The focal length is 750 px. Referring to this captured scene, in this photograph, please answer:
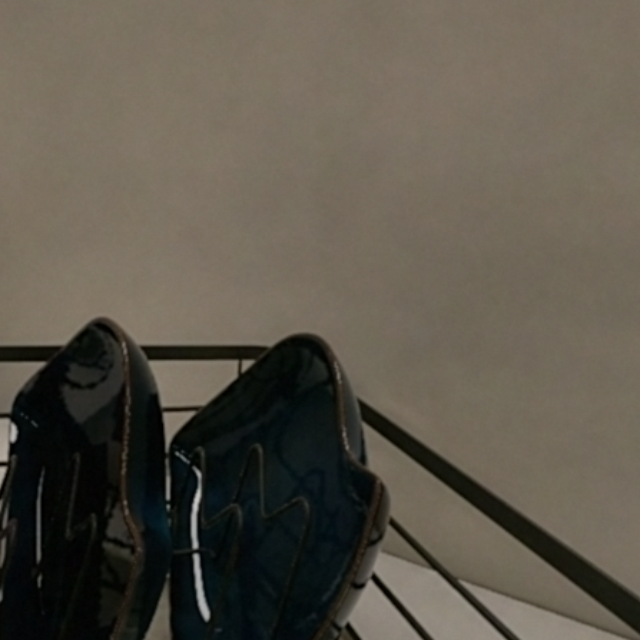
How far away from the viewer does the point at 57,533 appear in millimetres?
385

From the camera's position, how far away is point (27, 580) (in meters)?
0.373

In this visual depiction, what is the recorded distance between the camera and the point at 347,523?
334 mm

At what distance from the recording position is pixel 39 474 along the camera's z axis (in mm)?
405

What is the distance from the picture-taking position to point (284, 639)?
338 millimetres

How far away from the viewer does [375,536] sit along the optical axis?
11.34 inches
